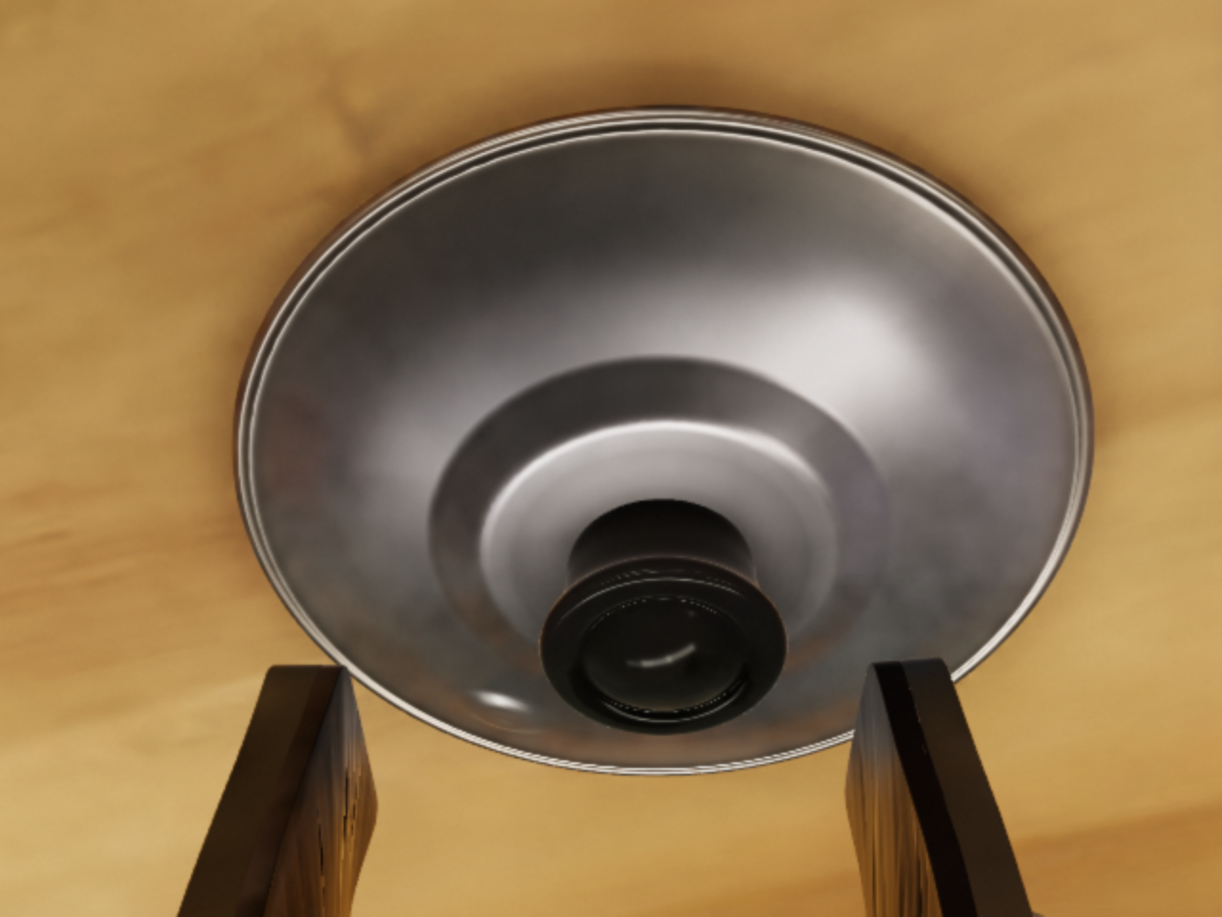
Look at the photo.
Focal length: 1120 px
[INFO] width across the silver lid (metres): 0.09
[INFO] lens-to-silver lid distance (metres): 0.11
